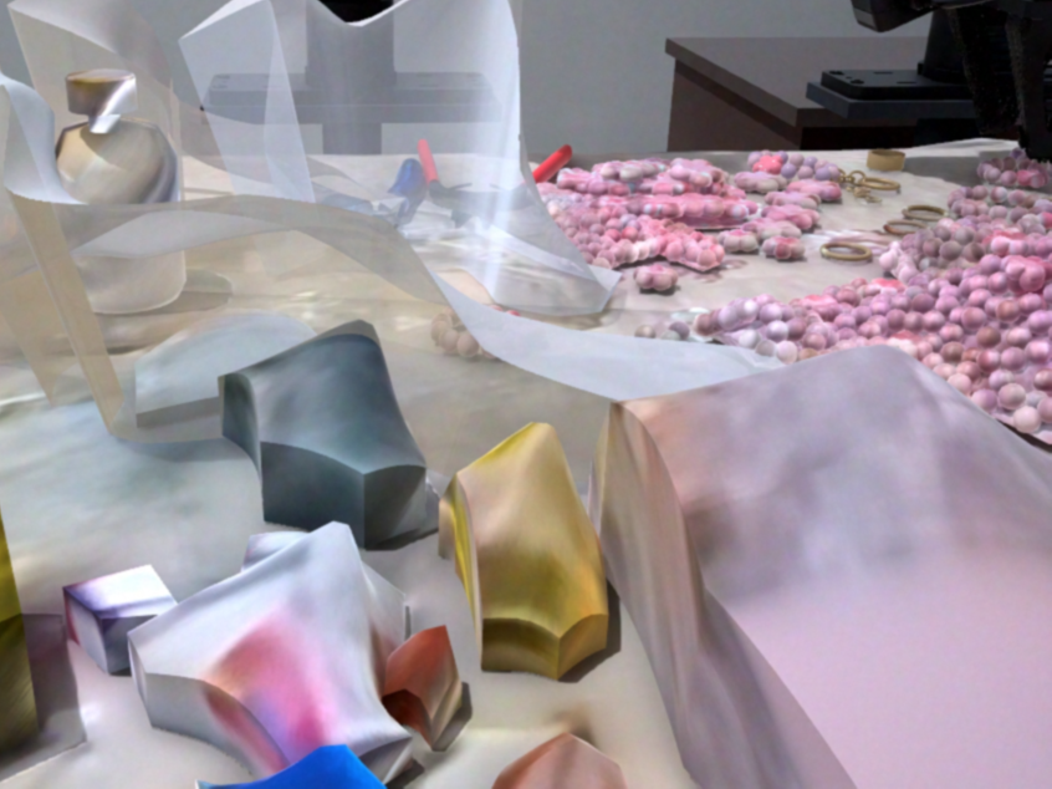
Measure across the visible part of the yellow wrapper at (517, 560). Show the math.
Actual size ≈ 3.6 cm
Opposite edges: (461, 582), (595, 531)
Size in pixels = √((595 - 461)² + (582 - 531)²) = 143 px
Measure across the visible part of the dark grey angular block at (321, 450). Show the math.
Actual size ≈ 4.4 cm
Opposite edges: (258, 475), (403, 419)
Size in pixels = √((403 - 258)² + (475 - 419)²) = 155 px
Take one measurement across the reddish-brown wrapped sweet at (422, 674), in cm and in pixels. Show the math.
Actual size ≈ 1.9 cm
Opposite edges: (392, 652), (461, 703)
Size in pixels = √((461 - 392)² + (703 - 652)²) = 86 px
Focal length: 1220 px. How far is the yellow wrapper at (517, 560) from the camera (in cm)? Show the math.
Distance from the camera = focal length · actual size / size in pixels = 1220 · 3.6 / 143 = 30.7 cm
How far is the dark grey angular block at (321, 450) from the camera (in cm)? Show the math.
Distance from the camera = focal length · actual size / size in pixels = 1220 · 4.4 / 155 = 34.6 cm
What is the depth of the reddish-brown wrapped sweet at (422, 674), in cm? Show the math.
Distance from the camera = focal length · actual size / size in pixels = 1220 · 1.9 / 86 = 27.0 cm
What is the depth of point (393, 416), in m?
0.34
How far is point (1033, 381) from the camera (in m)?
0.40
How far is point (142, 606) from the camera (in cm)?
27.9
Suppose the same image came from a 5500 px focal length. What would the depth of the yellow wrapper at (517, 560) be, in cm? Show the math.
Distance from the camera = focal length · actual size / size in pixels = 5500 · 3.6 / 143 = 138.5 cm
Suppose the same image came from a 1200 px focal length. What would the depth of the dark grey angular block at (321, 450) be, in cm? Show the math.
Distance from the camera = focal length · actual size / size in pixels = 1200 · 4.4 / 155 = 34.1 cm
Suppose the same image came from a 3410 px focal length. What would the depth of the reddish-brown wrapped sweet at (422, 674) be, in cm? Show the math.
Distance from the camera = focal length · actual size / size in pixels = 3410 · 1.9 / 86 = 75.3 cm
